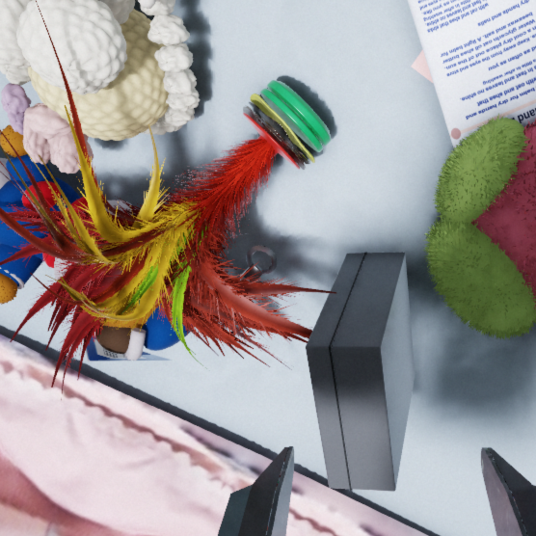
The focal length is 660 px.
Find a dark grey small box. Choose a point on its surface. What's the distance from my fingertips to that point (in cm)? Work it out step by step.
Where the fingertips would meet: pixel (387, 452), depth ≈ 20.2 cm
Dark grey small box: pixel (370, 352), depth ≈ 23.5 cm
Forward = object depth - fingertip depth = 23.5 - 20.2 = 3.3 cm
Right of the fingertips ≈ -0.5 cm
Down from the fingertips ≈ -2.7 cm
Total distance = √(forward² + right² + down²) = √(3.3² + (-0.5)² + (-2.7)²) = 4.3 cm
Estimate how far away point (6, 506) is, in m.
0.354
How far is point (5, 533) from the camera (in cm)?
34.1
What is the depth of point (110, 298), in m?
0.232
